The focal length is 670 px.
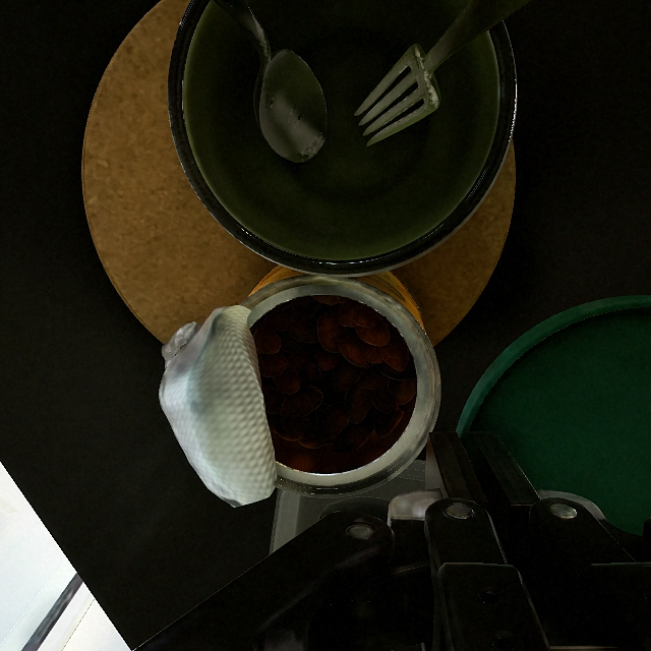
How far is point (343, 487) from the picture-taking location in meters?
0.25

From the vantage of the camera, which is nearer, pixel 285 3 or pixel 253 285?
pixel 285 3

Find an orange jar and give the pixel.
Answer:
[220,359]

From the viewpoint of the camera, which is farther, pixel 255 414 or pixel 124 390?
pixel 124 390

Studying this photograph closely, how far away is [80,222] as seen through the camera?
305 mm

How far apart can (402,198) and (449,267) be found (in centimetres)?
4.0

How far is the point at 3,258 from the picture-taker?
31.2 centimetres

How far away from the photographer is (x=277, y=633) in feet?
0.31

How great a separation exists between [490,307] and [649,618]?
22.2cm

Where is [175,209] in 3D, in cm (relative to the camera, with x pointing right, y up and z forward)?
(-6.5, 5.0, 29.0)

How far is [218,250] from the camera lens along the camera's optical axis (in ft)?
0.96

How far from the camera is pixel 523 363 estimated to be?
6.42 inches

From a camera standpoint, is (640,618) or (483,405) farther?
(483,405)

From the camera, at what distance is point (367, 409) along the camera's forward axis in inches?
10.82

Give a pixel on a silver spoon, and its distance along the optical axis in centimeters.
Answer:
(299,116), 26.1 centimeters

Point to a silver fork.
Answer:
(475, 10)

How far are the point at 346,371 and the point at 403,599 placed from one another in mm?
157

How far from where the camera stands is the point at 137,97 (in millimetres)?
279

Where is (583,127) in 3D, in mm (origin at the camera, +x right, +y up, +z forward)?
(107, 82, 279)

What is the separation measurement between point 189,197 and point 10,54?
9.8 cm
